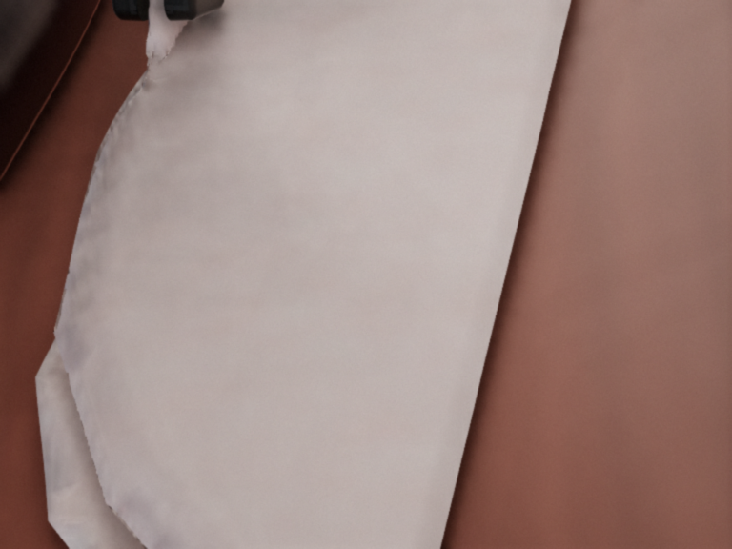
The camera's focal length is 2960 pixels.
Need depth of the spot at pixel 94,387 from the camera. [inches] 22.9 inches
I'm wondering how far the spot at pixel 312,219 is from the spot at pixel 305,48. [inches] 2.5 inches
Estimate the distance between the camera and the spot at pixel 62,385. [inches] 23.8 inches
